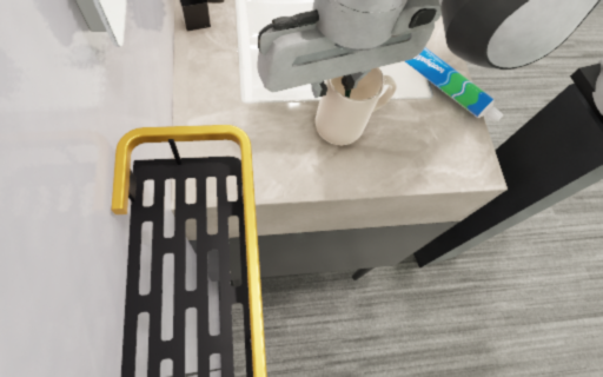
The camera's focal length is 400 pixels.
Give me the range from the camera to the surface at (335,329).
=> 127.0 cm.
Estimate the distance between the camera and the surface at (57,202).
=> 22.1 cm.
Pick the farther one: the surface at (90,85) or the surface at (572,229).
=> The surface at (572,229).
Guess how far the surface at (219,225) is from the lens.
=> 35.4 cm.
